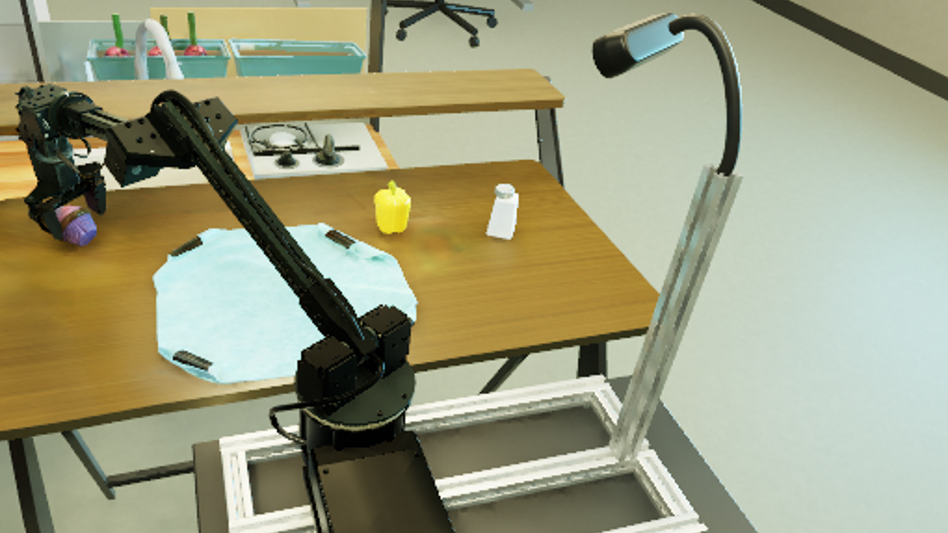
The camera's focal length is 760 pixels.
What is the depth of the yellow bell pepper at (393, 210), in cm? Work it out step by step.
Actual size ≈ 6.8 cm
Edge pixels: (393, 182), (393, 232)
Size in the image = 232 - 182 = 50 px
Distance = focal length * actual size / size in the image = 760 * 6.8 / 50 = 103.4 cm
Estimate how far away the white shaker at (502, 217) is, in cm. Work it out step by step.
Actual size ≈ 7.3 cm
Edge pixels: (499, 237), (509, 185)
Size in the image = sqrt((509 - 499)^2 + (237 - 185)^2) = 53 px
Distance = focal length * actual size / size in the image = 760 * 7.3 / 53 = 104.7 cm
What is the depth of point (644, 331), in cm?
93.6
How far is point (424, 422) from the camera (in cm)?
71.3
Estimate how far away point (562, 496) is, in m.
0.683
